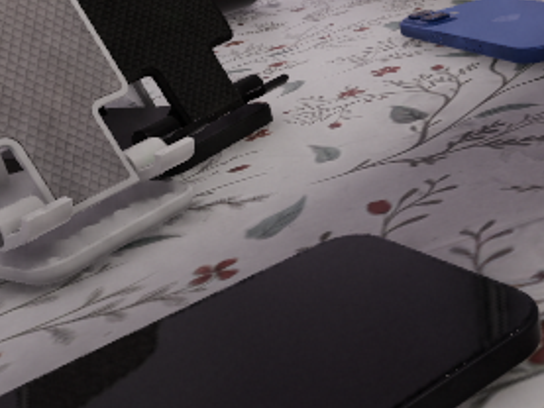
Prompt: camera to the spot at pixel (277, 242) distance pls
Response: about 25.5cm

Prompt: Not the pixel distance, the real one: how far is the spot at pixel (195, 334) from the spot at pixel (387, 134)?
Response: about 16.1cm

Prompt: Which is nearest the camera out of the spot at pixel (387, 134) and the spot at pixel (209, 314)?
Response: the spot at pixel (209, 314)

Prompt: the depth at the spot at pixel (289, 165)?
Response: about 32.0cm

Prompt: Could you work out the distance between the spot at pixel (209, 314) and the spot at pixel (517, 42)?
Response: about 24.8cm

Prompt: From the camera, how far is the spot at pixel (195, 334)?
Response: about 19.0cm

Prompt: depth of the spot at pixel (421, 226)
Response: about 24.0cm

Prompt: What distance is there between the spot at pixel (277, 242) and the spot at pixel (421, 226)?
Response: about 4.4cm

